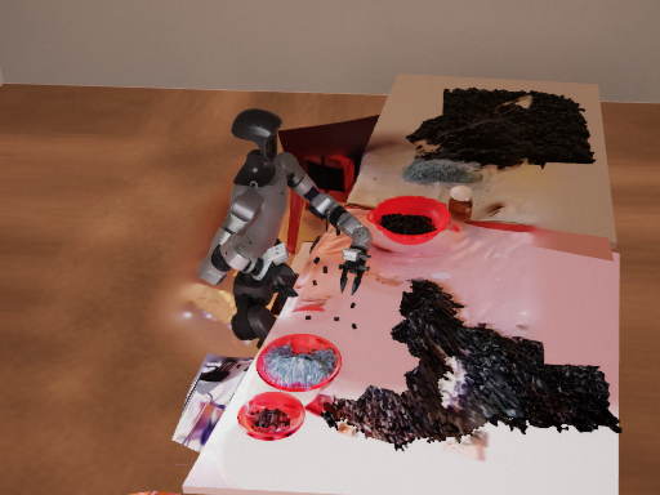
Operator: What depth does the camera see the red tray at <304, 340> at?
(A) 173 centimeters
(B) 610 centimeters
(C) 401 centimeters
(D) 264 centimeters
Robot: D
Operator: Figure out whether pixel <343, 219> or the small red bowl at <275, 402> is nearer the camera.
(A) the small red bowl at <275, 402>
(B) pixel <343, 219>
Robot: A
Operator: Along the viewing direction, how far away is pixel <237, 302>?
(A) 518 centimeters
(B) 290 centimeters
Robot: B
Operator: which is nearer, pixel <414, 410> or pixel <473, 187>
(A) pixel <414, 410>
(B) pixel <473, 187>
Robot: A
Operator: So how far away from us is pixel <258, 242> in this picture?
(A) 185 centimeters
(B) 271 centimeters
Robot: B
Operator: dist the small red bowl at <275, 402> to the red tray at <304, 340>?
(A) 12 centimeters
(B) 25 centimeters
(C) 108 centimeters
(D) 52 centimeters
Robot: B
